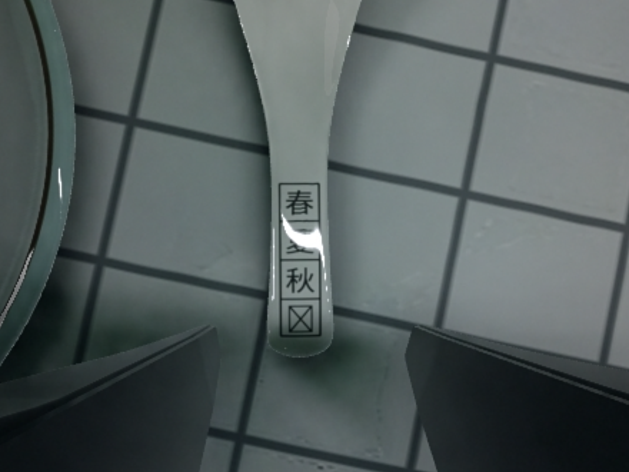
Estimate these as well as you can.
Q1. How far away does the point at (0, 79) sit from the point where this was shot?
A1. Approx. 0.105 metres.

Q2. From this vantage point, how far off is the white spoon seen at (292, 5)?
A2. Approx. 0.121 metres.

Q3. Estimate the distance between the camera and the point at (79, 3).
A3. Approx. 0.120 metres.

